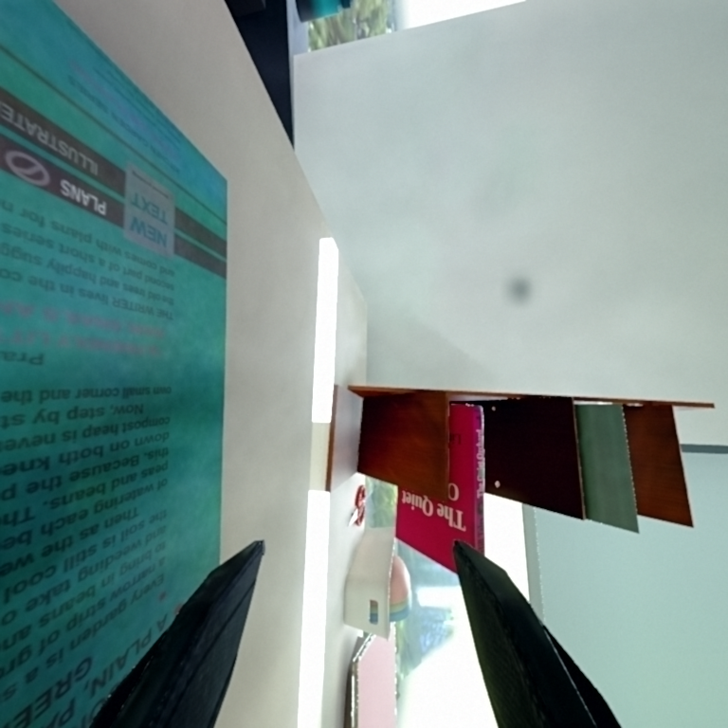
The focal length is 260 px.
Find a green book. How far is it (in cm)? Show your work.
Location: (599, 485)
Edges: (596, 404), (612, 526)
Size in pixels = √((612 - 596)² + (526 - 404)²) = 123 px
Real size ≈ 16.0 cm
Depth = focal length × real size / size in pixels = 260 × 16.0 / 123 = 33.8 cm
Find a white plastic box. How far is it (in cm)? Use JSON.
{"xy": [366, 579], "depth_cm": 52.8}
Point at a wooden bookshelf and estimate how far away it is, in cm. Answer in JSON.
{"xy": [386, 437], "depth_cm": 53.4}
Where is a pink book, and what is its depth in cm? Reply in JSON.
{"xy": [434, 540], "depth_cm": 40.9}
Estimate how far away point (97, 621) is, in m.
0.09
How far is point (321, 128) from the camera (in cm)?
118.2
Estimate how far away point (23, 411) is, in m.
0.07
